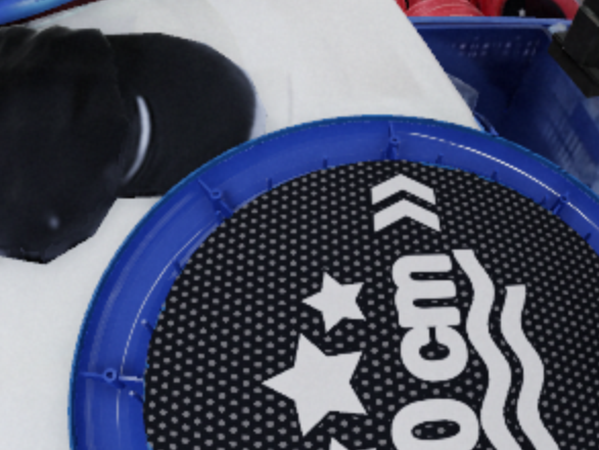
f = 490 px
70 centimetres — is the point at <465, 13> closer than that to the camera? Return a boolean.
false
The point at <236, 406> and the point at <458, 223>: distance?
Roughly 13.6 centimetres in a straight line.
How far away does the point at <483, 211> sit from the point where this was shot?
The depth is 23.6 centimetres.
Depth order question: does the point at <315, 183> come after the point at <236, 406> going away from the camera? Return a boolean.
true
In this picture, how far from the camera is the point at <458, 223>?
Depth: 23.2 centimetres.
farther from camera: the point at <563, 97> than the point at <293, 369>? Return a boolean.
true
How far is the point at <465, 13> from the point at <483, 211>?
The distance is about 111.3 centimetres.
